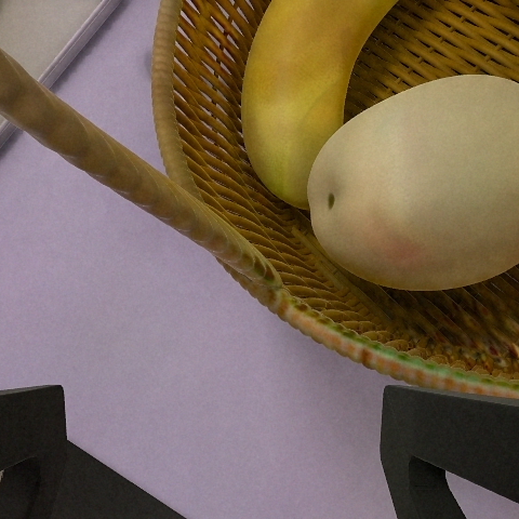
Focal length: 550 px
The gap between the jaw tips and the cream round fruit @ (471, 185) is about 10 cm.
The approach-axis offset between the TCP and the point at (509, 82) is 8 cm.
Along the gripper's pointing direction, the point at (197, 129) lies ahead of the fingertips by 12 cm.
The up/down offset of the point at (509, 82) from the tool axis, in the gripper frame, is 7 cm up.
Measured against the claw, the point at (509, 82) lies right.
